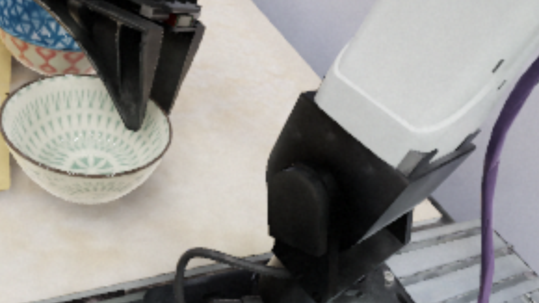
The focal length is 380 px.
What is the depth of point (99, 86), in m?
0.32
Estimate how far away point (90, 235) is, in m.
0.28
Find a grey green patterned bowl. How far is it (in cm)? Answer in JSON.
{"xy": [47, 136], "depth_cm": 30.8}
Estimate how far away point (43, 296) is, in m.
0.24
